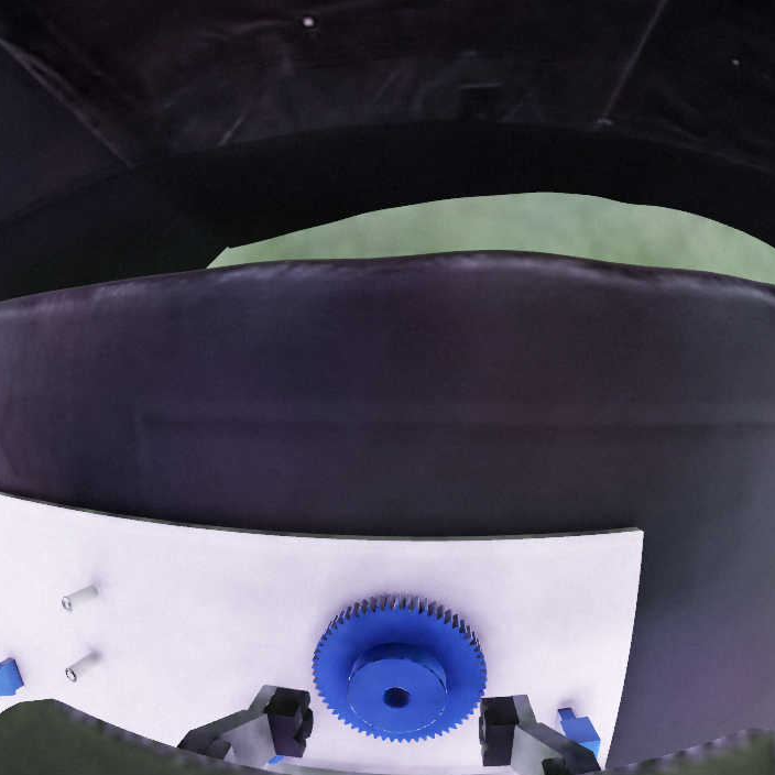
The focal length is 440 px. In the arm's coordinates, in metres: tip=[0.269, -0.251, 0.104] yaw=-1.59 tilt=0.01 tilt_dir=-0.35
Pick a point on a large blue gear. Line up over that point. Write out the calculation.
Large blue gear: pixel (419, 687)
Going straight down, the gripper lands at: (399, 669)
Error right in the image ≈ 0.008 m
Error up in the image ≈ 0.006 m, ignoring height (the point only appears below the landing spot because of the viewpoint)
Image right, in the arm's axes = (cos(yaw), sin(yaw)) = (cos(-1.59), sin(-1.59)) = (-0.019, -1.000)
Image up, in the arm's axes = (-sin(yaw), cos(yaw)) = (1.000, -0.019)
Move = error right · image right + error up · image up = 0.008 · (-0.019, -1.000) + 0.006 · (1.000, -0.019) = (0.006, -0.008) m
Target = tip + move = (0.269, -0.251) + (0.006, -0.008) = (0.275, -0.259) m
Distance to move = √(0.006² + (-0.008)²) = 0.010 m
Lined up before moving (within 0.02 m)? 0.010 < 0.02, so yes
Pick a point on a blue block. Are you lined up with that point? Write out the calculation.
Blue block: pixel (11, 664)
Going straight down, the gripper lands at: (399, 669)
Error right in the image ≈ -0.233 m
Error up in the image ≈ -0.052 m
Image right, in the arm's axes = (cos(yaw), sin(yaw)) = (cos(-1.59), sin(-1.59)) = (-0.019, -1.000)
Image up, in the arm's axes = (-sin(yaw), cos(yaw)) = (1.000, -0.019)
Move = error right · image right + error up · image up = -0.233 · (-0.019, -1.000) + (-0.052) · (1.000, -0.019) = (-0.048, 0.234) m
Target = tip + move = (0.269, -0.251) + (-0.048, 0.234) = (0.221, -0.017) m
Distance to move = √((-0.048)² + 0.234²) = 0.239 m
Lined up (within 0.02 m)? 0.239 ≥ 0.02, so no
